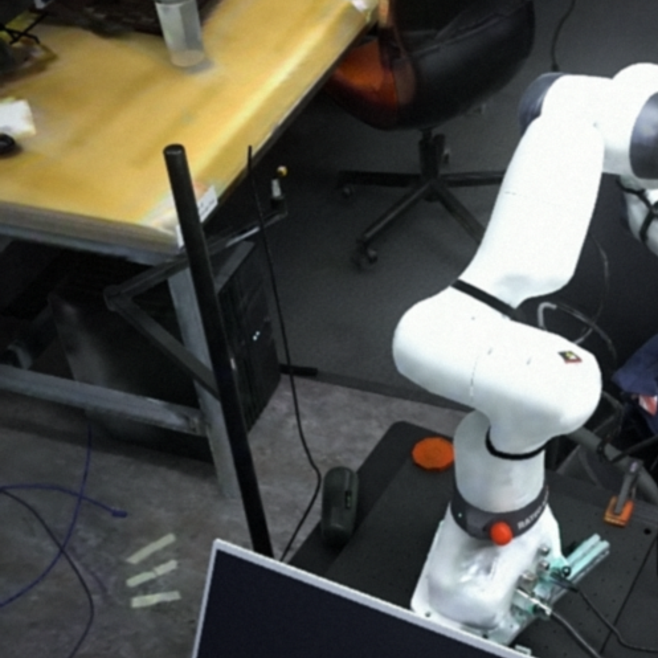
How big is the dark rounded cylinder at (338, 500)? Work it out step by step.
Actual size ≈ 11.5 cm
Edge pixels: (334, 544), (342, 466)
Size in pixels = √((342 − 334)² + (544 − 466)²) = 78 px
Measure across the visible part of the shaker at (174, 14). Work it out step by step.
Actual size ≈ 8.8 cm
Edge pixels: (159, 18), (197, 10)
Size in pixels = √((197 − 159)² + (18 − 10)²) = 39 px
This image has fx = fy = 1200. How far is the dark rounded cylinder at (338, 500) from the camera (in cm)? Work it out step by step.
Depth = focal length × actual size ÷ size in pixels = 1200 × 11.5 ÷ 78 = 176.9 cm
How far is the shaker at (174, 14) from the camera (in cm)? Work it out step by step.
Depth = focal length × actual size ÷ size in pixels = 1200 × 8.8 ÷ 39 = 270.8 cm
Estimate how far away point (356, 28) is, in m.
2.911
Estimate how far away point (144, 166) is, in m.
2.479
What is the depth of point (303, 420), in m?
2.944
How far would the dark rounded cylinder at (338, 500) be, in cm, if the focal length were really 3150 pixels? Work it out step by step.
Depth = focal length × actual size ÷ size in pixels = 3150 × 11.5 ÷ 78 = 464.4 cm
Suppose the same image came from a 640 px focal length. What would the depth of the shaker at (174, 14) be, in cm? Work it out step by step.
Depth = focal length × actual size ÷ size in pixels = 640 × 8.8 ÷ 39 = 144.4 cm
